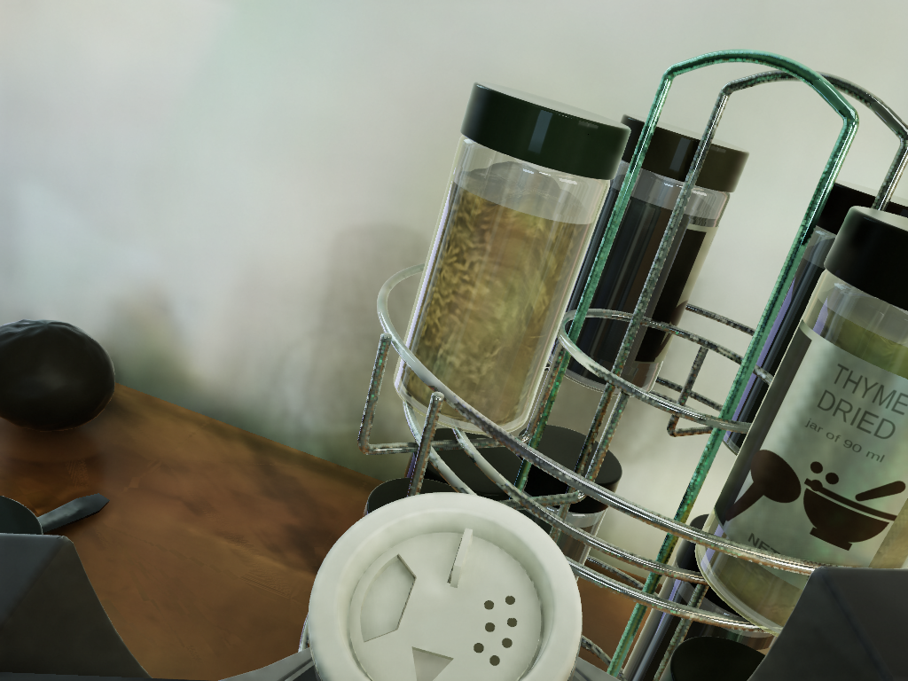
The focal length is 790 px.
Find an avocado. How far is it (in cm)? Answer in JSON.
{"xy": [78, 373], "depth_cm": 39.6}
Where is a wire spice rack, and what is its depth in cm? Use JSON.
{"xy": [845, 138], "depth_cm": 17.9}
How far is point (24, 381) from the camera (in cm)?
38.6
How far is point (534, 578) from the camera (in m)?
0.124
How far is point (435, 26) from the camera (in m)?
0.374
